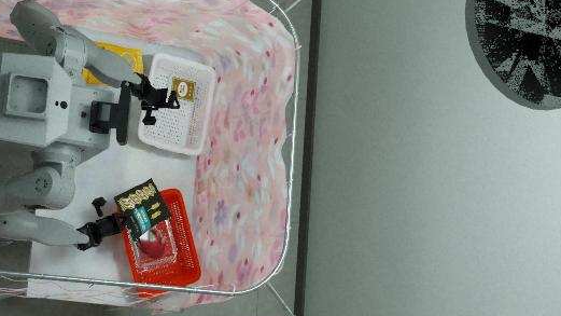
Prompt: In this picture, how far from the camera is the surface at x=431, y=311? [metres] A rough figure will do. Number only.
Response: 4.4

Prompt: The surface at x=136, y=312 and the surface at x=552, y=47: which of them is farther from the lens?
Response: surface at x=136, y=312

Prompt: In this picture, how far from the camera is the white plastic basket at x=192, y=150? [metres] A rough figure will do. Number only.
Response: 4.4

